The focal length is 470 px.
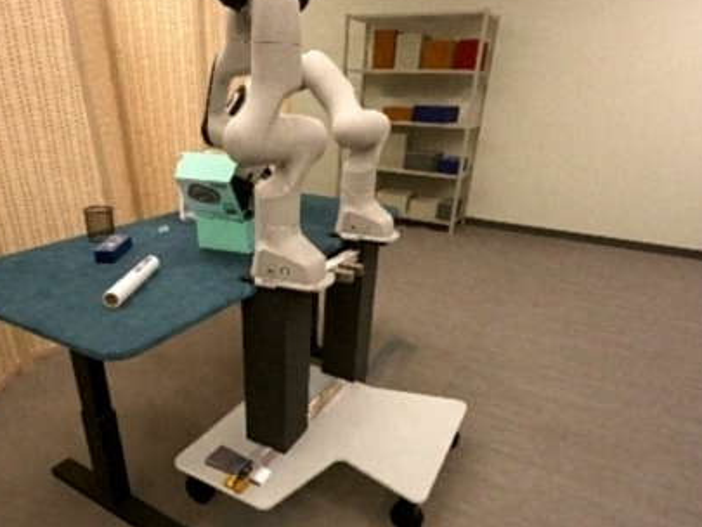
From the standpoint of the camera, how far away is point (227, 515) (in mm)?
1347

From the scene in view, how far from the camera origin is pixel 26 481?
139.6 centimetres

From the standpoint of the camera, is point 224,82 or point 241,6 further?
point 224,82

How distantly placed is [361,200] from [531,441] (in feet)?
3.706

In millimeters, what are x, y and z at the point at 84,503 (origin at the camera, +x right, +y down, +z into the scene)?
(-836, 750, 1335)

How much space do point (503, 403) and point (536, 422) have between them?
6.08 inches

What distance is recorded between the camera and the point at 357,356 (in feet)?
5.790

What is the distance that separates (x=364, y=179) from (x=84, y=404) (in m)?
1.076

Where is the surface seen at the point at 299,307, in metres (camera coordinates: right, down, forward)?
(-0.142, 0.121, 1.246)

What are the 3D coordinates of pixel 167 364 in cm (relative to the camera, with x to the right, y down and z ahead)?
(-87.0, 48.0, 212.4)

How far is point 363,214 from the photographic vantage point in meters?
1.590

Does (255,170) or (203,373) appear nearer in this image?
(255,170)

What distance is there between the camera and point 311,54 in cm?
156.4

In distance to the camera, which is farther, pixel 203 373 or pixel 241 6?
pixel 203 373

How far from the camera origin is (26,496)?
4.388 ft

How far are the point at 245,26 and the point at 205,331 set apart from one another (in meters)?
1.669

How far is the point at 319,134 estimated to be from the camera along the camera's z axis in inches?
45.24

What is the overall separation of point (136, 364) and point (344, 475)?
1.159 meters

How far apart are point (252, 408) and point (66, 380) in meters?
1.142

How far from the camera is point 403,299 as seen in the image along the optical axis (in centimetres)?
306.7

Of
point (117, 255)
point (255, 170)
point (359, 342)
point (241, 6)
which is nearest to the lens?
point (241, 6)

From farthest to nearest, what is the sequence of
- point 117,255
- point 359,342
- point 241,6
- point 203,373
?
point 203,373, point 359,342, point 117,255, point 241,6

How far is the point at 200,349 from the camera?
2283mm
